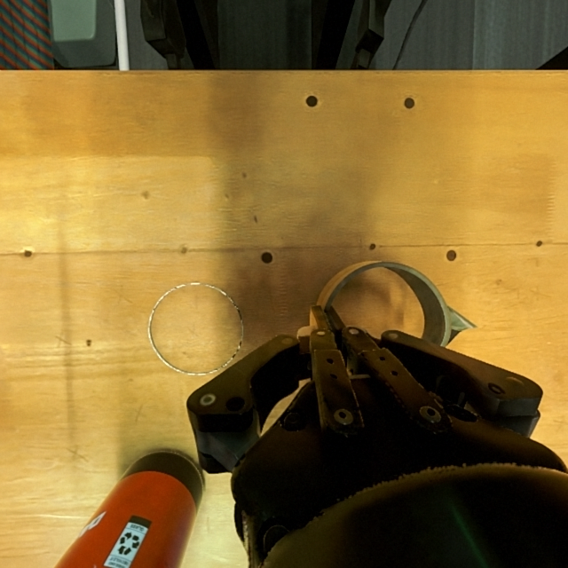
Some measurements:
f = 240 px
- estimated depth of the tape roll located at (437, 310): 15.9 centimeters
- true distance pixel (26, 379) to the tape roll located at (437, 310): 33.1 centimeters
- estimated depth of pixel (251, 374): 9.5 centimeters
- pixel (137, 492) observed depth: 17.1 centimeters
- est. distance pixel (156, 258) to pixel (251, 374): 15.4 centimeters
- Euclidean distance pixel (137, 492) to pixel (323, 140): 30.0 centimeters
- pixel (26, 379) range from camera: 20.8 centimeters
